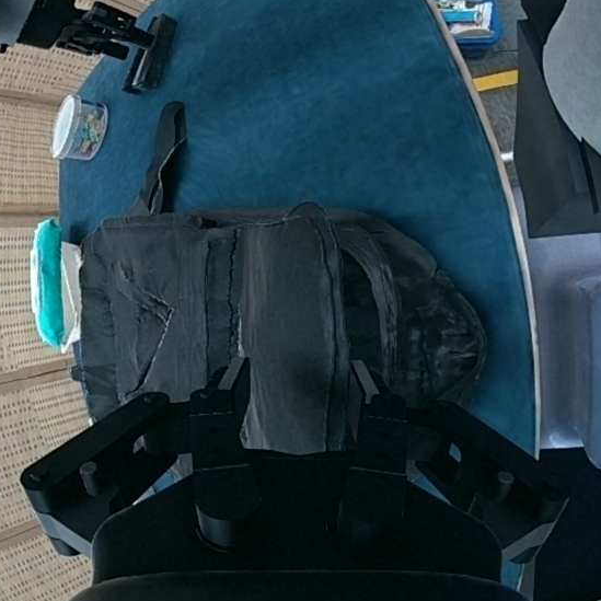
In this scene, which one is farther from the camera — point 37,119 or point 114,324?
point 37,119

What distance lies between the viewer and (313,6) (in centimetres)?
23.9

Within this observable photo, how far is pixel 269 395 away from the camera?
19.7 cm

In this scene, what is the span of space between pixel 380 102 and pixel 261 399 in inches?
8.94

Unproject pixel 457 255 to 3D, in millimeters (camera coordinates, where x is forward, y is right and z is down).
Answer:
(206, 102, -30)

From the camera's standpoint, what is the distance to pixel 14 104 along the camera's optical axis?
0.689 metres

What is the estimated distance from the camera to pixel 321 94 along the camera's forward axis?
24.6 cm

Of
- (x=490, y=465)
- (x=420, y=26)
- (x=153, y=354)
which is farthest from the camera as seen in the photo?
(x=153, y=354)

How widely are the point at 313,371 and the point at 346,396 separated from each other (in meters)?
0.021

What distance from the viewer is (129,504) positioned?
80mm

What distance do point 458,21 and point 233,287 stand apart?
0.974m

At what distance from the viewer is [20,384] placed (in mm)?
748

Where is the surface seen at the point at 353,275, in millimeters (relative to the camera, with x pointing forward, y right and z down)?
(207, 32, -15)

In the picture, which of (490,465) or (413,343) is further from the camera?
(413,343)

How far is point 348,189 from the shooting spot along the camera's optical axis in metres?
0.243

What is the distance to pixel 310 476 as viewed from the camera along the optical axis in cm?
7.2

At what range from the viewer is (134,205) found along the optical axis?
0.372m

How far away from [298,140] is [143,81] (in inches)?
10.22

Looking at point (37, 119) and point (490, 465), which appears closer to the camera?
point (490, 465)

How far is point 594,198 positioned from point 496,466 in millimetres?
182

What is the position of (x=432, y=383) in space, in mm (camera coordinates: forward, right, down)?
(200, 84, 52)

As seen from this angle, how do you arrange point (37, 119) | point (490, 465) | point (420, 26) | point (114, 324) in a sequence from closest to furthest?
point (490, 465) < point (420, 26) < point (114, 324) < point (37, 119)

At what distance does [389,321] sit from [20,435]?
3.640 ft
